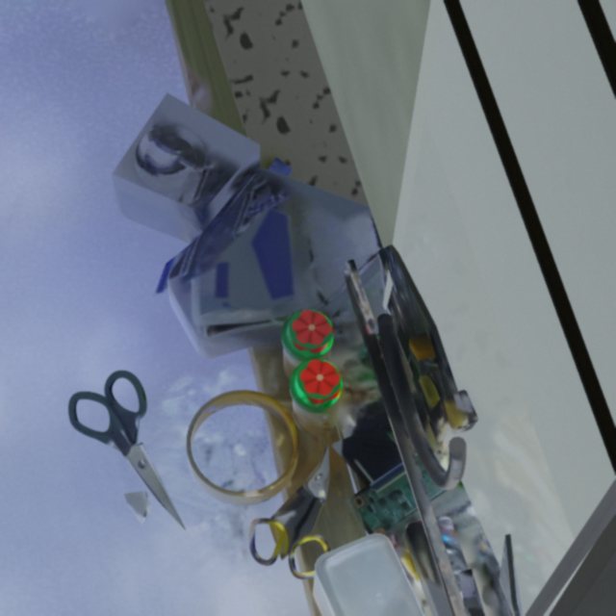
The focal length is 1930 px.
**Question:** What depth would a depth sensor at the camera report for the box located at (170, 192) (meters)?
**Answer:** Looks like 1.5 meters.

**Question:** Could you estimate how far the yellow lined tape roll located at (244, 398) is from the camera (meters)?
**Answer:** Estimated at 1.5 meters.

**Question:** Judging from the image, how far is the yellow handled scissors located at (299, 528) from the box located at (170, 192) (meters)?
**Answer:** Around 0.3 meters, point to point.

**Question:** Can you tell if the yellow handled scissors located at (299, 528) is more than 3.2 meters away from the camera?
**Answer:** no

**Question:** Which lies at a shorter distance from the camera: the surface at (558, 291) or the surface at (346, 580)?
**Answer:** The surface at (558, 291) is closest.

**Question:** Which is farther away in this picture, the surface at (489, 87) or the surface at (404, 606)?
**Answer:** I think the surface at (404, 606).

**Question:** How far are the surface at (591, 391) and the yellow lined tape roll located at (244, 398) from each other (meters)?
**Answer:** ~0.7 meters

